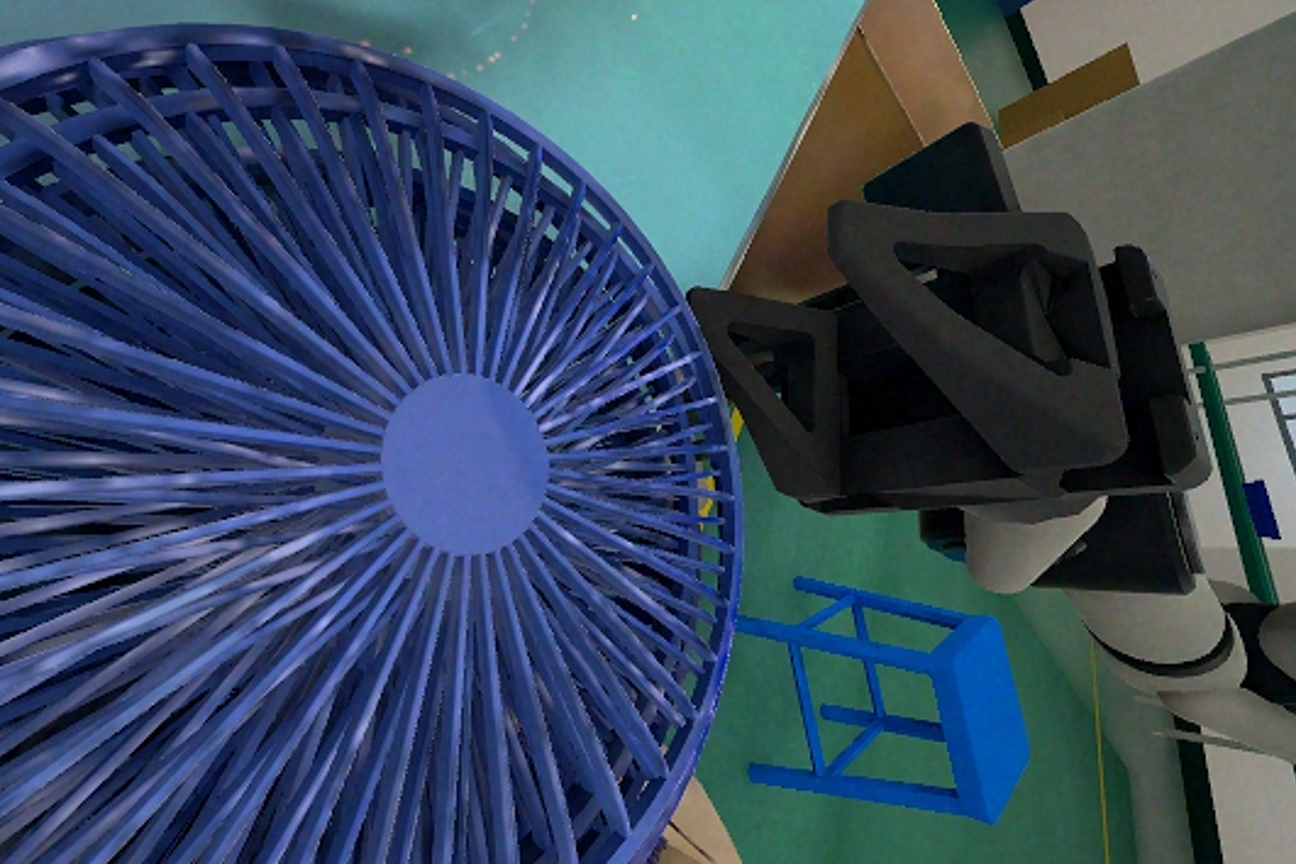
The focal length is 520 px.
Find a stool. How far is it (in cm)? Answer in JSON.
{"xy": [1001, 740], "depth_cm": 95.6}
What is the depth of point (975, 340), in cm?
11.3
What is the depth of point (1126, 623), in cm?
27.9
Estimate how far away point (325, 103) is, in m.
0.086
